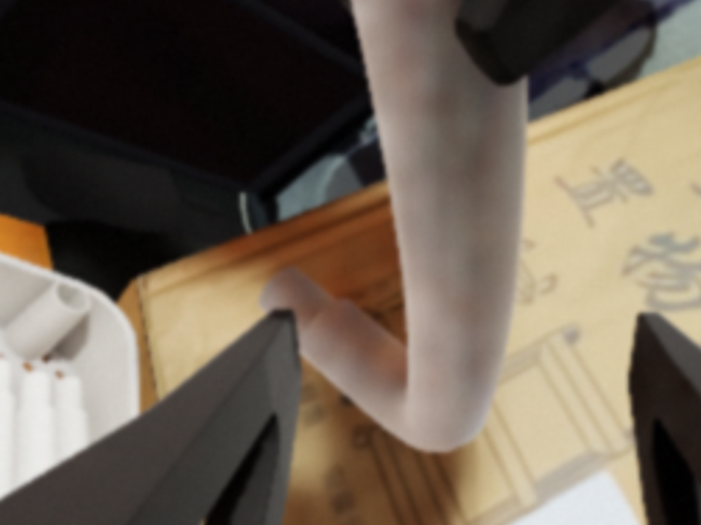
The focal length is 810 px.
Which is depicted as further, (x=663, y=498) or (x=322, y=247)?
(x=322, y=247)

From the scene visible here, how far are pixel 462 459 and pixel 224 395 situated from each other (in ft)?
1.007

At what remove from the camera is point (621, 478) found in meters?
0.353

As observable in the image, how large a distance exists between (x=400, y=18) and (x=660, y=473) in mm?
65

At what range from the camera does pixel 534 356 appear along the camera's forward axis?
395mm

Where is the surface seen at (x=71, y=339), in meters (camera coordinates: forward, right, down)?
(0.471, -0.147, 0.039)

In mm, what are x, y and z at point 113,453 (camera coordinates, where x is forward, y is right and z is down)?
(79, -21, 17)

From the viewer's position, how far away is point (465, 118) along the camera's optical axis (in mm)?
98

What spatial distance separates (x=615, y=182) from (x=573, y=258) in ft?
0.183

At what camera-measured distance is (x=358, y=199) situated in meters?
0.485

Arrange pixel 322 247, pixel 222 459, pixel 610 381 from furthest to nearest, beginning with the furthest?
pixel 322 247 → pixel 610 381 → pixel 222 459

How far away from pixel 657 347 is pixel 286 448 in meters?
0.051

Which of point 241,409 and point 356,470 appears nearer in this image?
point 241,409

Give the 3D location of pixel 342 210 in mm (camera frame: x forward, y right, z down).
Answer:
(484, -3, -32)

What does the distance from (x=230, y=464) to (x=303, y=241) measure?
38.8cm

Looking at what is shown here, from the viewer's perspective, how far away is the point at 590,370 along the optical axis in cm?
38.2

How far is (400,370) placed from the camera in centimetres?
22.7

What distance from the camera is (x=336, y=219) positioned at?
0.481m

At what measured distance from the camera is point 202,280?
0.483m

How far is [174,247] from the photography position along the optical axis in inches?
23.80

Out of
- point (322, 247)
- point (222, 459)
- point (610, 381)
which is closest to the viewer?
point (222, 459)

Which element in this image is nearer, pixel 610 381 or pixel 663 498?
pixel 663 498

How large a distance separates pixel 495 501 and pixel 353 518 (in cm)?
6.5
